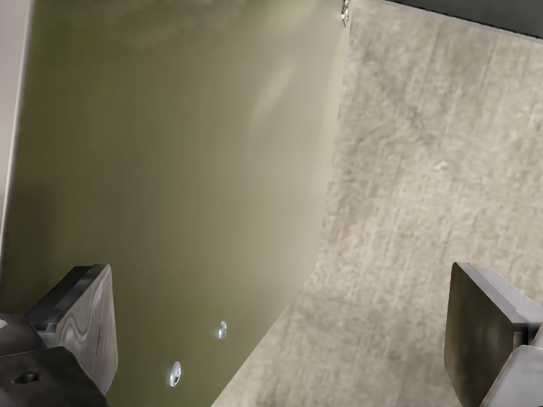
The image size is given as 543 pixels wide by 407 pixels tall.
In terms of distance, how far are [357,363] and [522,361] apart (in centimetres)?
89.7

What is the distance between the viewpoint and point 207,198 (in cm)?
26.9

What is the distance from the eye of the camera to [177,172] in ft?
0.737

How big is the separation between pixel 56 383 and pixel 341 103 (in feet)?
2.906

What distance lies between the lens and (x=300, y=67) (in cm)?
46.8

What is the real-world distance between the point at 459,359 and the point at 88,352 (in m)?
0.065

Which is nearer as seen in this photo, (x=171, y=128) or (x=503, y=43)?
(x=171, y=128)

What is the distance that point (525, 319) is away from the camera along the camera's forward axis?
0.104 meters

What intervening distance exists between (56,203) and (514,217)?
83.7 centimetres

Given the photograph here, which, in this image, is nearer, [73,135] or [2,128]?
[2,128]

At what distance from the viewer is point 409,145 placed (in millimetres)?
922

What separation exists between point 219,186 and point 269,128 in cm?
10.5

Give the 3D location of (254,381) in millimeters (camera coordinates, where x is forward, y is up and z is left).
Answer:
(965, -241, 22)

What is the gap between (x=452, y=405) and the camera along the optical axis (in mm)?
925

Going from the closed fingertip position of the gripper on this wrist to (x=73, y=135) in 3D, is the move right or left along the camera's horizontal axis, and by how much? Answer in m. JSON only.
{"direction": "left", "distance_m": 0.043}

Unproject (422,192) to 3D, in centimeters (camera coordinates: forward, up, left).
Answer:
(92.2, 1.4, -19.4)

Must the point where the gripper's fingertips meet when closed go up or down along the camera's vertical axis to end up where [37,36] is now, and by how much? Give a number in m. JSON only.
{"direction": "up", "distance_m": 0.051}

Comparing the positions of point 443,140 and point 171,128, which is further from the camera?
point 443,140

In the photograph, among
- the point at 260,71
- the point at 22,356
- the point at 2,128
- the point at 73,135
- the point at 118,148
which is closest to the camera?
the point at 22,356

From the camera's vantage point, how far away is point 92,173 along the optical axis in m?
0.160

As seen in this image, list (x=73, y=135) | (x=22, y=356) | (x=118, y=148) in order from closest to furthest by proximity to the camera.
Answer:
(x=22, y=356) < (x=73, y=135) < (x=118, y=148)

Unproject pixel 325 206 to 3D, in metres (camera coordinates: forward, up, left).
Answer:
(0.942, -0.004, -0.071)

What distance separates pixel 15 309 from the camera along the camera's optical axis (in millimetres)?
134

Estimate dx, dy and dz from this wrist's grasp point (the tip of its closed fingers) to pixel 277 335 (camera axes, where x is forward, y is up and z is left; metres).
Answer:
(0.811, -0.156, -0.006)

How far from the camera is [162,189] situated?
8.38 inches

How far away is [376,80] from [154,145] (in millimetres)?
759

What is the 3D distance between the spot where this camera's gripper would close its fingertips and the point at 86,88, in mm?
61
